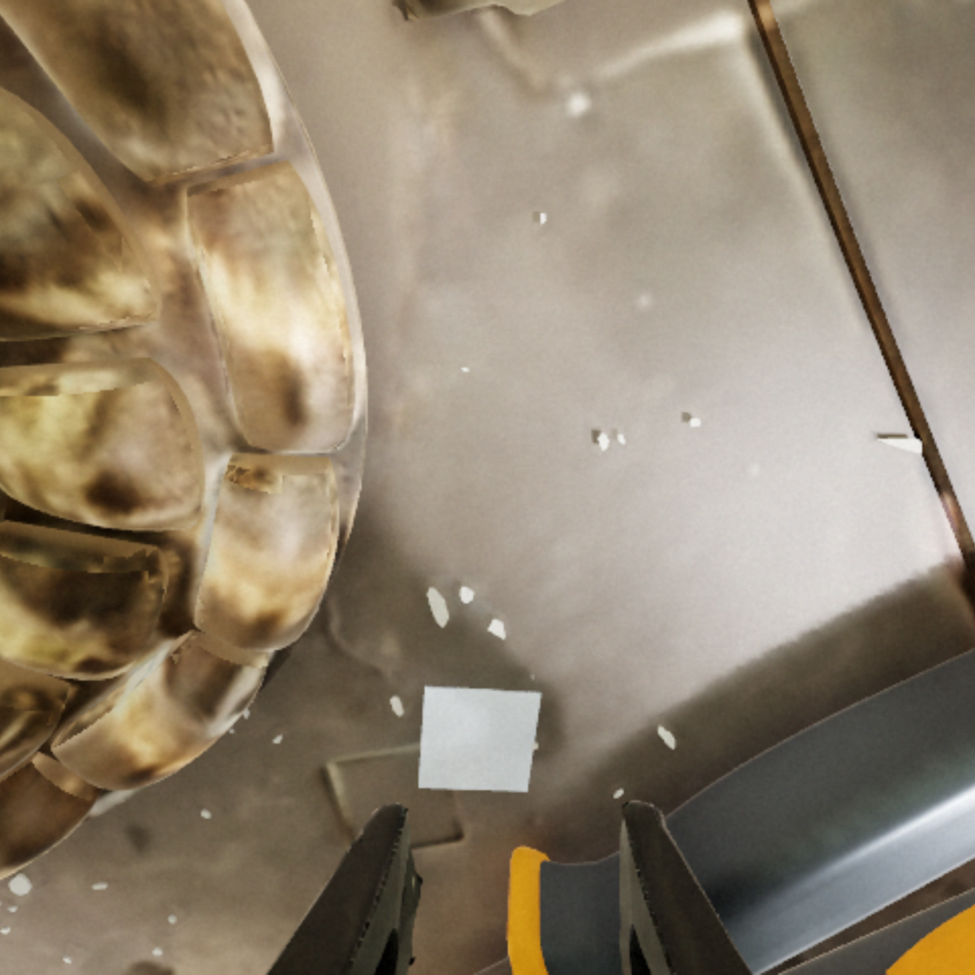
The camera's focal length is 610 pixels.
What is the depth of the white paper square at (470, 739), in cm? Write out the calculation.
Actual span ≈ 1.9 cm
Endpoints: (422, 736), (533, 743)
Span in the image = sqrt((533 - 422)^2 + (743 - 736)^2) = 111 px
Distance = focal length * actual span / span in the image = 610 * 1.9 / 111 = 10.4 cm
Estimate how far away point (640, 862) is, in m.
0.077
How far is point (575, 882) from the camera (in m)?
0.108
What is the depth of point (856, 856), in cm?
8.6
